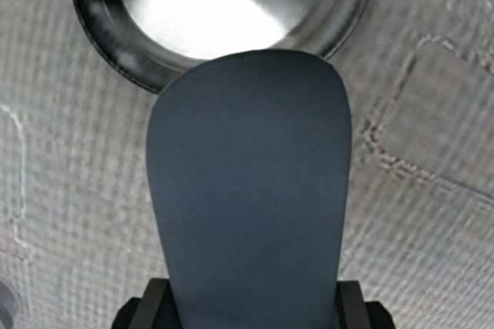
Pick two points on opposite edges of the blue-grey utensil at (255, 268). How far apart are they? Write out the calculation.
Actual span ≈ 3.7 cm
Edge pixels: (166, 268), (338, 268)
Span in the image = 338 − 166 = 172 px
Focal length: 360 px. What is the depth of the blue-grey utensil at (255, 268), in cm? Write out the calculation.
Depth = focal length × actual span / span in the image = 360 × 3.7 / 172 = 7.7 cm
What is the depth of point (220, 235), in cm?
6.9
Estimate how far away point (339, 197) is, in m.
0.066
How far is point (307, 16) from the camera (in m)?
0.153
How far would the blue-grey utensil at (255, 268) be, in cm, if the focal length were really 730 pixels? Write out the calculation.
Depth = focal length × actual span / span in the image = 730 × 3.7 / 172 = 15.7 cm
